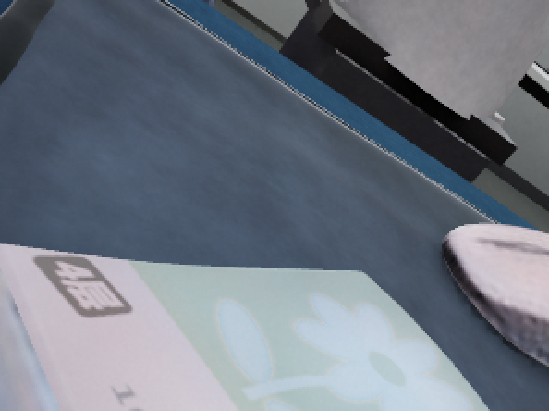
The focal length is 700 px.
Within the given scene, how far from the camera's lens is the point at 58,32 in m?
0.19

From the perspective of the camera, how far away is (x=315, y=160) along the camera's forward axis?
235 mm

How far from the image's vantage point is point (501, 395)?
180 millimetres

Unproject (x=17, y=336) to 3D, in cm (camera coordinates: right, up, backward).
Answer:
(-2.7, -1.4, -7.6)

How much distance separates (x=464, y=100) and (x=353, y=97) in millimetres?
79

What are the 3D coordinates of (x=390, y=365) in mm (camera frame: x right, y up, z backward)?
(19, -27, -115)

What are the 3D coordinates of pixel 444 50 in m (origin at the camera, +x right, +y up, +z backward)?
(0.113, 0.102, -0.463)

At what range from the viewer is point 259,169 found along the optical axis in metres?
0.20

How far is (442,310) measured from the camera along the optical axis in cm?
20.2

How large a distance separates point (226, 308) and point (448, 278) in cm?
14.1

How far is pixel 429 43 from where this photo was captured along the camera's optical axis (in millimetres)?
462

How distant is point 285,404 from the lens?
89 millimetres

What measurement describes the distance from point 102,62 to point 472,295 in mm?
129

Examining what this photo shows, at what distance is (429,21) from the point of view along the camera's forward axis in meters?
0.46

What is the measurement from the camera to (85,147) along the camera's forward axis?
5.99 inches

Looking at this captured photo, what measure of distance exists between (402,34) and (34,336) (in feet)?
1.39
